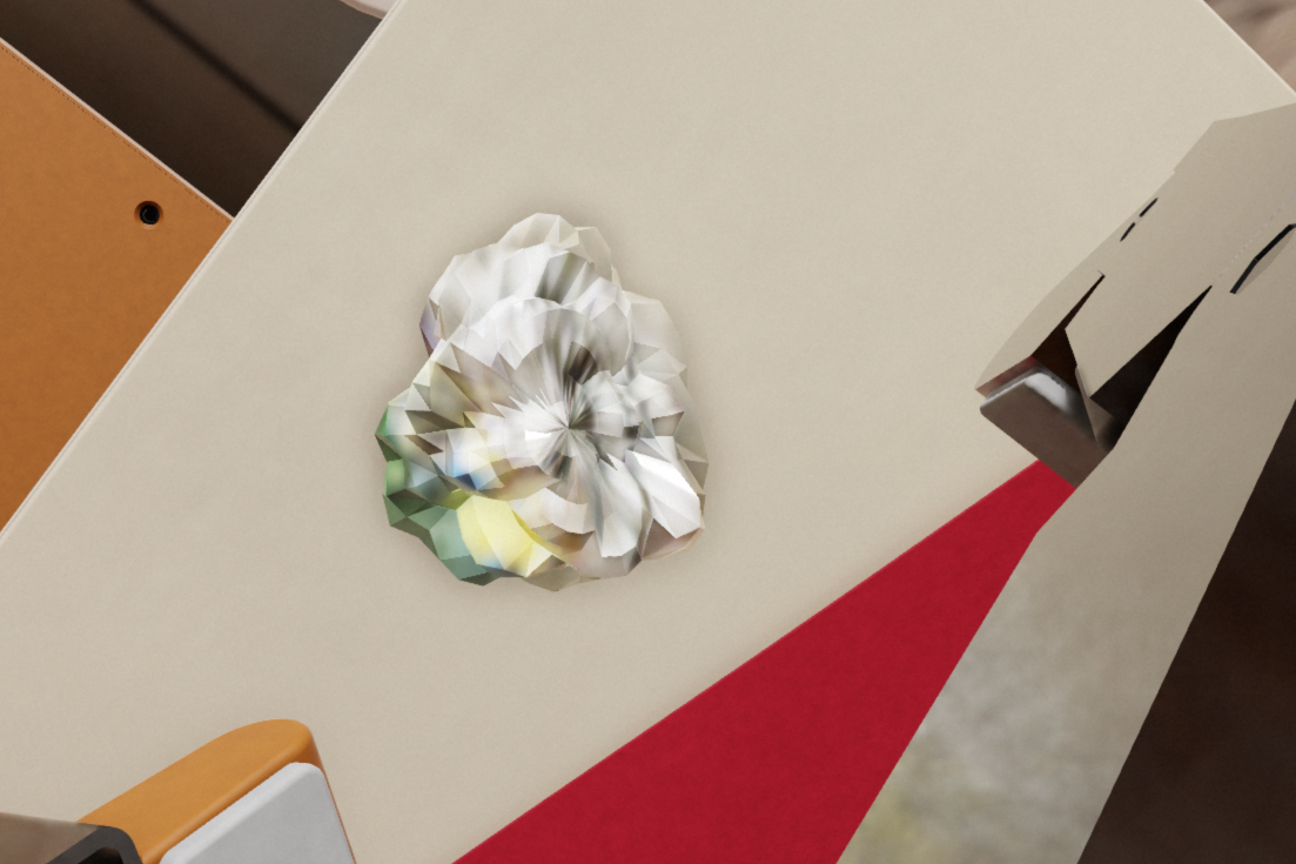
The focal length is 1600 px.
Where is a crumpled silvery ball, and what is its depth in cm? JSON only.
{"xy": [512, 409], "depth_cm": 23.3}
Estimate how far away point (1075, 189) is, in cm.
27.0
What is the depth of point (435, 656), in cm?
26.1
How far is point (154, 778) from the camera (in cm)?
19.0
